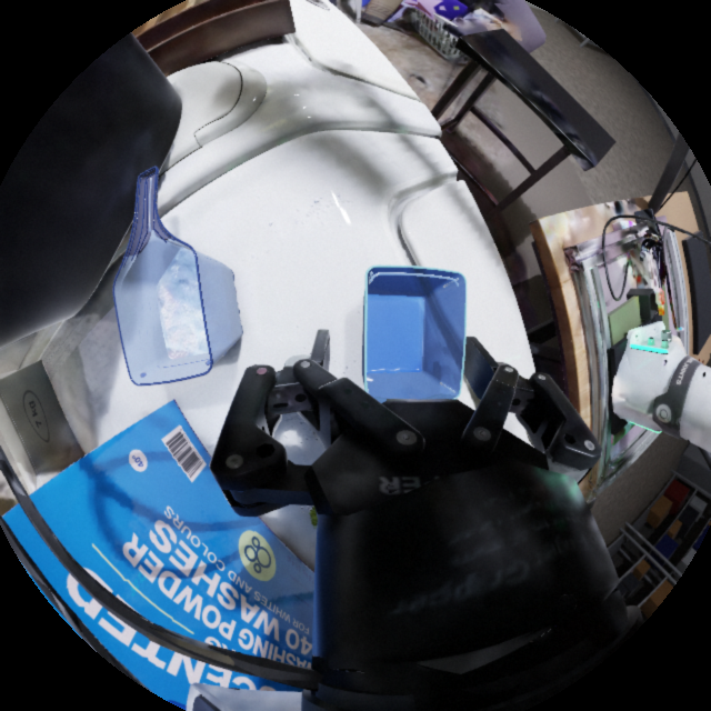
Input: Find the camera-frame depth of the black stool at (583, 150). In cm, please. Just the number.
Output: 34.1
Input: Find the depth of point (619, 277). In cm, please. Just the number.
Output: 30.7
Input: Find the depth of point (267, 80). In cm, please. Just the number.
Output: 13.7
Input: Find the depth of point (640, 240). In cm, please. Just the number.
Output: 26.7
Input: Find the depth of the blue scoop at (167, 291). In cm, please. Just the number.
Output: 15.1
